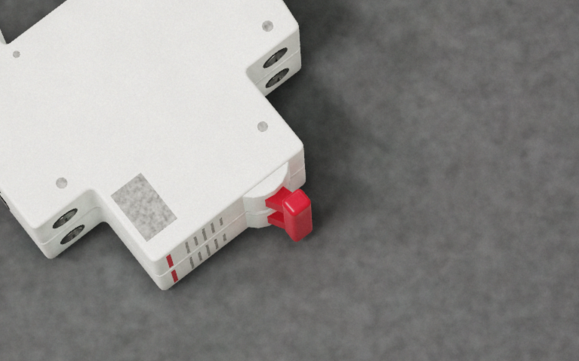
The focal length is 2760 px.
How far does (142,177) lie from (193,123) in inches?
0.69

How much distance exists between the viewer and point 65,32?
2.132 ft

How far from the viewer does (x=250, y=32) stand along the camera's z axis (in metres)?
0.649

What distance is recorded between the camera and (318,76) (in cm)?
68.4

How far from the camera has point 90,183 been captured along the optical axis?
64.1cm

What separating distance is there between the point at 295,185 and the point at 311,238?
14 millimetres

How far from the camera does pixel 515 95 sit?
68.2 cm

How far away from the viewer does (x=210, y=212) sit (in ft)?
2.097

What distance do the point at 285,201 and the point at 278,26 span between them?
4.2cm

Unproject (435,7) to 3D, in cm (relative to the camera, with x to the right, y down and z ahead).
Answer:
(3.6, -4.3, 68.8)

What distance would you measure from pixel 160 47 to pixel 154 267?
5.2 cm

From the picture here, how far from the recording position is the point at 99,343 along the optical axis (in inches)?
26.38

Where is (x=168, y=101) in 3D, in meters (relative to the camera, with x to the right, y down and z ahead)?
(-0.028, -0.019, 0.645)

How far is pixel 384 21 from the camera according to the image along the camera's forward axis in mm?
687

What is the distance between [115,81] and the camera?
0.647 metres

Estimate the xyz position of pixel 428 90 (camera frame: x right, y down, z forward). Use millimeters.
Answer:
(34, -22, 683)

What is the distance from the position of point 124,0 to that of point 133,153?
0.123 ft

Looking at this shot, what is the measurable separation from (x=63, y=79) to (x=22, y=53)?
12 millimetres
